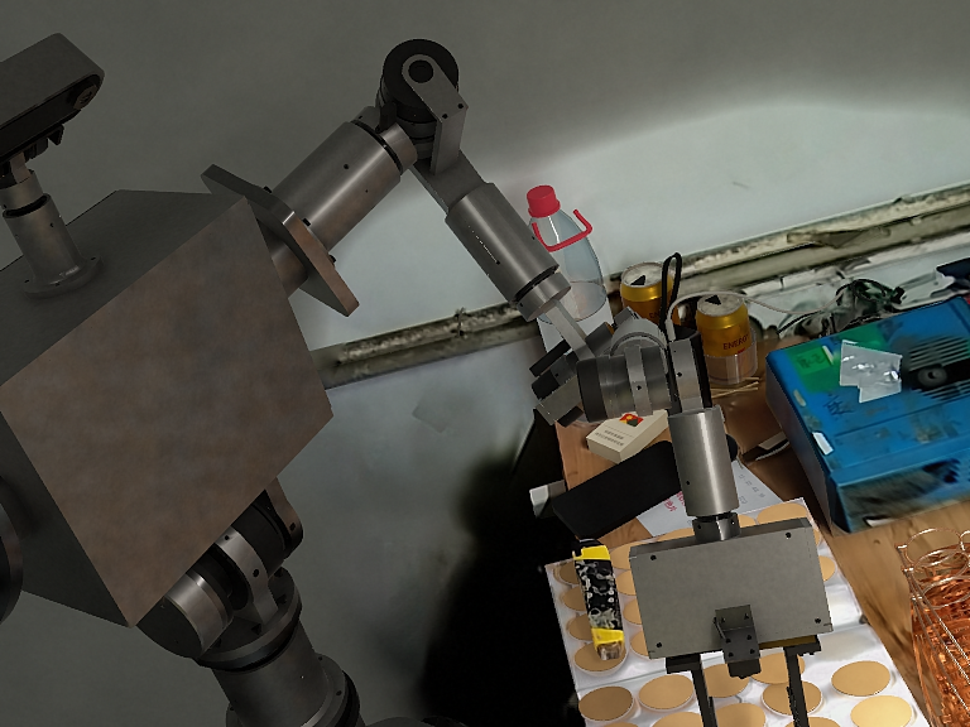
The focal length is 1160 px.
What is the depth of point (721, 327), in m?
1.432
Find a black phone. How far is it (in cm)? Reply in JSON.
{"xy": [604, 491], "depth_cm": 135.4}
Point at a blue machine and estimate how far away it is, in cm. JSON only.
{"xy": [896, 448], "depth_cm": 117.6}
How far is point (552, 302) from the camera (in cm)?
119.0
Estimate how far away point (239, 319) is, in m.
1.012
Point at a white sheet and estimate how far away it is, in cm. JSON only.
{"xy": [850, 645], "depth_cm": 104.6}
